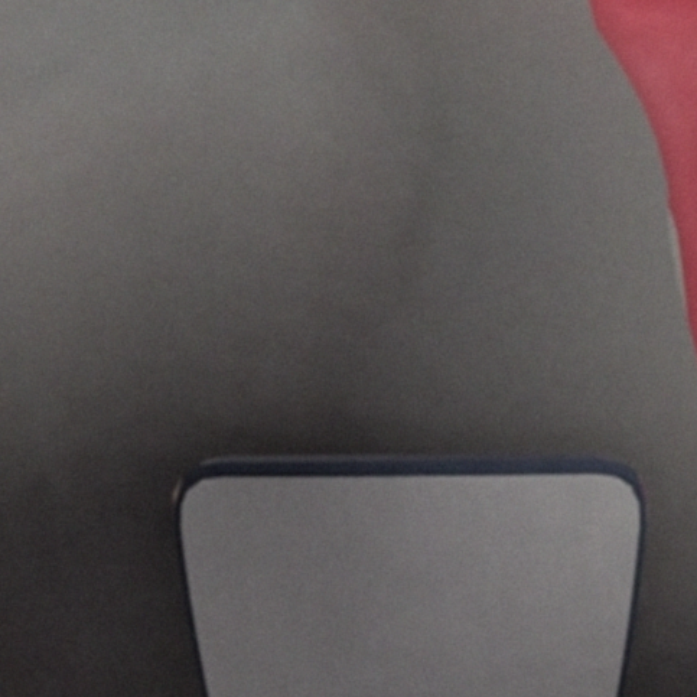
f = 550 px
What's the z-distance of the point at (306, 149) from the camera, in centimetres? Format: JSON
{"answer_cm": 11.4}
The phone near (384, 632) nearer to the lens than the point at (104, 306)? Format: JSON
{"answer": true}
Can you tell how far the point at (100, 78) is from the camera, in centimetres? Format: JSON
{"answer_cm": 12.1}
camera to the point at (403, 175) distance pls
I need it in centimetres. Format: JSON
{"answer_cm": 11.2}
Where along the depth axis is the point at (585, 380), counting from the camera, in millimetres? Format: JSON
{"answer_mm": 108}
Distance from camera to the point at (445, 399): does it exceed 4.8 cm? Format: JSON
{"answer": true}
